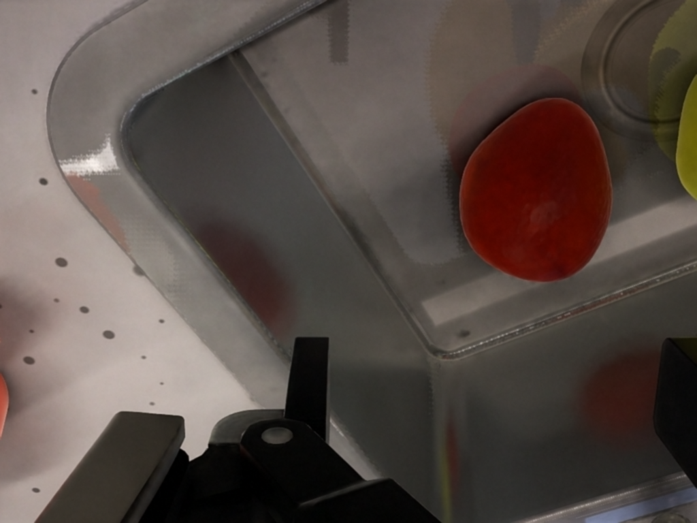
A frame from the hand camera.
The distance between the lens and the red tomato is 8 inches.
